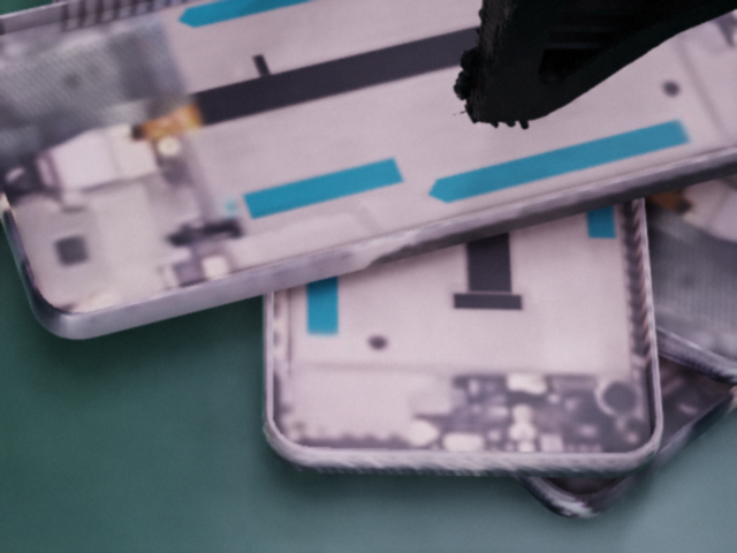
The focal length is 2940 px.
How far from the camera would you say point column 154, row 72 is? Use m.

0.594 m

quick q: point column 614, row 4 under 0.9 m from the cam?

Yes

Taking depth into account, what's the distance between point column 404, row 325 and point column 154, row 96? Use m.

0.070 m

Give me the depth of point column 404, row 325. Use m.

0.573 m

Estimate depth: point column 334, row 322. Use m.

0.573 m

